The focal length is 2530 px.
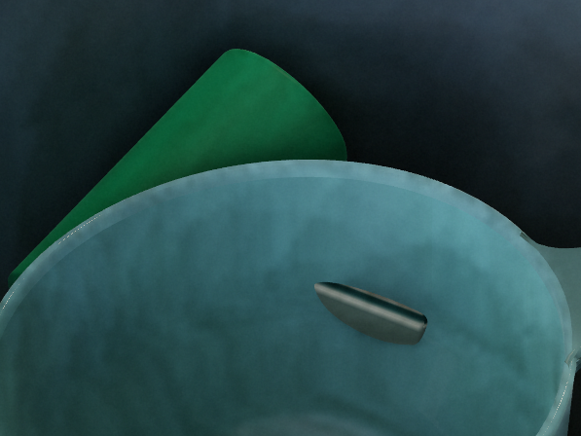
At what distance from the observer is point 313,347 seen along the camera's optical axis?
1.428 ft

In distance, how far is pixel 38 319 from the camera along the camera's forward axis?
407 mm

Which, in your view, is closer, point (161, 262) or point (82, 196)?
point (161, 262)

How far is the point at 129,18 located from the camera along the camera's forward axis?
0.46 m

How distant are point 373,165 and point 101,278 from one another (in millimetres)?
48

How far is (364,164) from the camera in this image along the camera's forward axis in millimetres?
415

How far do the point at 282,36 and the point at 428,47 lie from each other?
0.03 metres

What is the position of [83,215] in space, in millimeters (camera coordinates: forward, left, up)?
(440, 36, 0)

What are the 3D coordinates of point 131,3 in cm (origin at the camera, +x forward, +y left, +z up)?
(46.2, 2.9, 3.9)

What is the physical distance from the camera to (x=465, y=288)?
1.366ft

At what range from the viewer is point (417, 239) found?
0.42 m

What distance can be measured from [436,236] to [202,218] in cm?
3.9

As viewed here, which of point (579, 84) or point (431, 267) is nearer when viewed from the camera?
point (431, 267)

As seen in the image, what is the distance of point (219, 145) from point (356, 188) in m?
0.03

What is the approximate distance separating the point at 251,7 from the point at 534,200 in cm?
6.4

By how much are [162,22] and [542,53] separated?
0.229 feet

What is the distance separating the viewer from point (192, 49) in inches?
18.49

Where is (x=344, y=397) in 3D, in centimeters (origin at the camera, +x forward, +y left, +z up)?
(43.6, -0.9, -3.1)

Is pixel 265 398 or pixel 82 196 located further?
pixel 82 196

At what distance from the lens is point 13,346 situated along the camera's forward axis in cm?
40.0

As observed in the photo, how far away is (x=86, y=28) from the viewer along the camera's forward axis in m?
0.46
